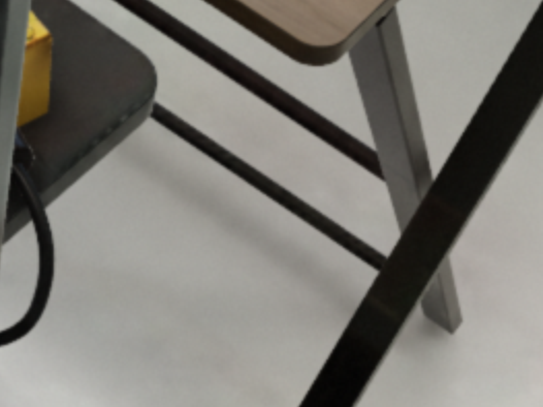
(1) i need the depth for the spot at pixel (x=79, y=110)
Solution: 98.6 centimetres
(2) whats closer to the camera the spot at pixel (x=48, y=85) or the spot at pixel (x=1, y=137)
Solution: the spot at pixel (x=1, y=137)
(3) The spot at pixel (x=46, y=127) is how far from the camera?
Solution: 97.8 centimetres
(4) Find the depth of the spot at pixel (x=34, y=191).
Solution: 93.6 centimetres
